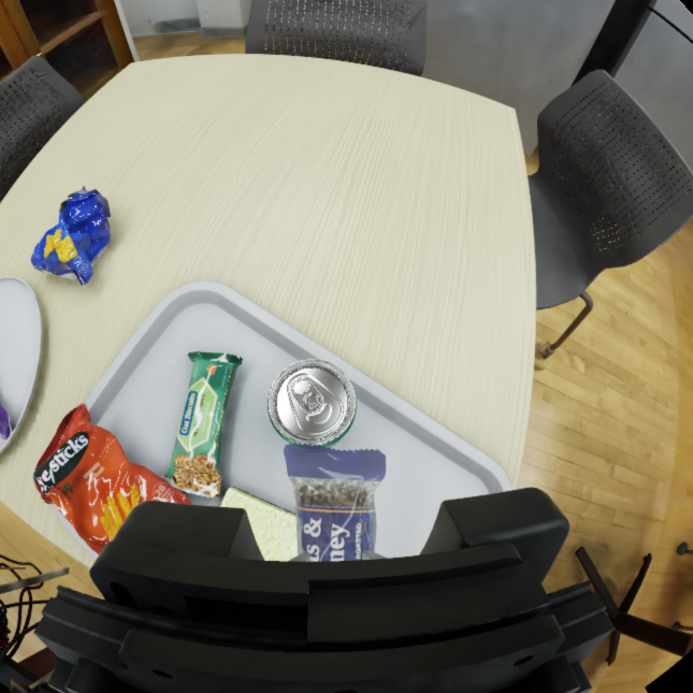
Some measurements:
From the lens, pixel column 133, row 581 is about 0.03 m away.
Pixel column 645, row 328 appears at a camera distance of 1.26 m.
The depth gap between the green soda can at pixel column 330, row 402 and the farther green snack bar at pixel column 186, row 464 is 0.05 m.
The camera's distance to the blue chip bag at pixel column 75, row 241 comes out to 0.30 m.
